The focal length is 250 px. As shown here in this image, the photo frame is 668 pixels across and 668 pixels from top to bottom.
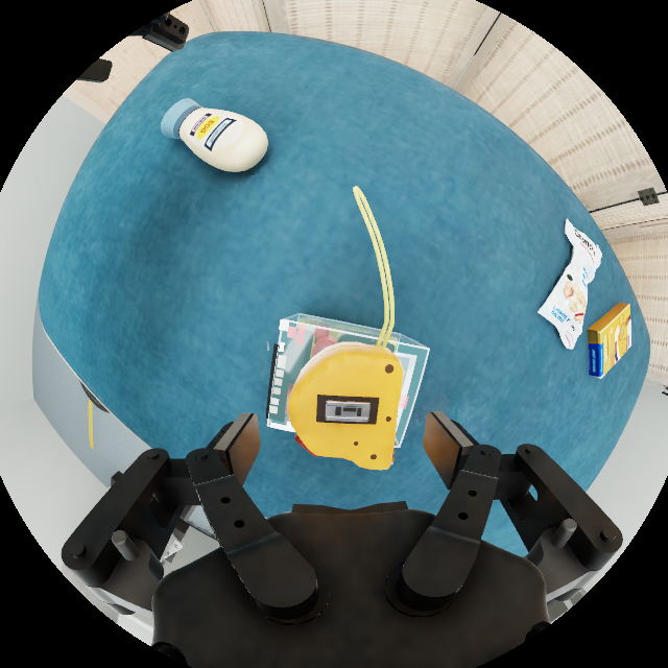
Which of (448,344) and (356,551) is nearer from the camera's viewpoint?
(356,551)

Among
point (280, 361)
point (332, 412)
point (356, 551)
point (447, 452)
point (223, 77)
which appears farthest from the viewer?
point (223, 77)

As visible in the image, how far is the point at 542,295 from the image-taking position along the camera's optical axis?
9.92 inches

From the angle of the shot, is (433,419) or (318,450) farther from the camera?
(318,450)

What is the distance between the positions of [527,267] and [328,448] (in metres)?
0.317

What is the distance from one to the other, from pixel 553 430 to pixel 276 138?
1.934ft

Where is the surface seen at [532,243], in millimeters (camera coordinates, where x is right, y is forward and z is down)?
(264, 243, -120)

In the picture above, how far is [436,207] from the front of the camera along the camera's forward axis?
0.240 metres

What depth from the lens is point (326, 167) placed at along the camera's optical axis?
9.25 inches

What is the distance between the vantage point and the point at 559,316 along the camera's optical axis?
0.241 metres

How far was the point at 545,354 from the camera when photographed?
262 millimetres

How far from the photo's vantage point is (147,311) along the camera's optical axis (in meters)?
0.256

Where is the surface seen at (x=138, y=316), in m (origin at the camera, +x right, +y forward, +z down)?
(-0.256, 0.257, -0.023)

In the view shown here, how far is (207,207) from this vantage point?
0.240 metres

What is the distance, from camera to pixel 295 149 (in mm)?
231

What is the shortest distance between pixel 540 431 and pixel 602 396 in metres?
0.207

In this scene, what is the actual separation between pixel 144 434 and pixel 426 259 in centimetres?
45.1
